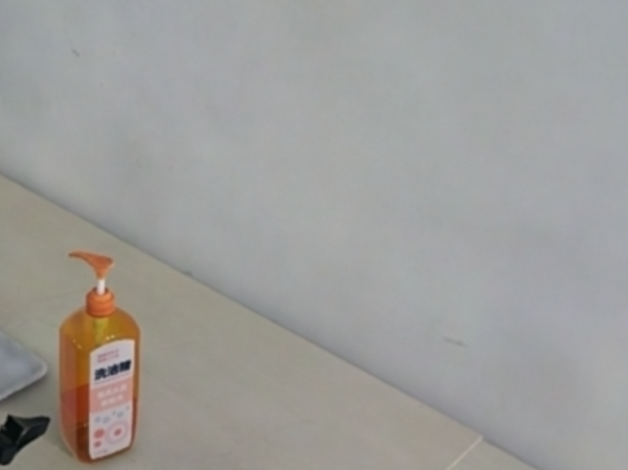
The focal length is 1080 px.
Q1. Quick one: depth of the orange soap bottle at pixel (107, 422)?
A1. Estimated at 4.6 feet.

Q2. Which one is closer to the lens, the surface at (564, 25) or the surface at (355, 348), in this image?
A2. the surface at (564, 25)

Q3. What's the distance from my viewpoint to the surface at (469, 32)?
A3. Roughly 4.4 feet.

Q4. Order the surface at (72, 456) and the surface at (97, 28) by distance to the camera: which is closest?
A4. The surface at (72, 456).

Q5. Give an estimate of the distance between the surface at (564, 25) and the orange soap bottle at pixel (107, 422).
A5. approx 2.5 feet

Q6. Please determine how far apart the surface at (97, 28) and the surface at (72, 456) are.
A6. That's roughly 2.4 feet.

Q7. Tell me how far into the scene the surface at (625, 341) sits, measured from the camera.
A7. That's 4.5 feet.

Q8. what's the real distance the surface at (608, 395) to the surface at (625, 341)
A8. About 0.3 feet.

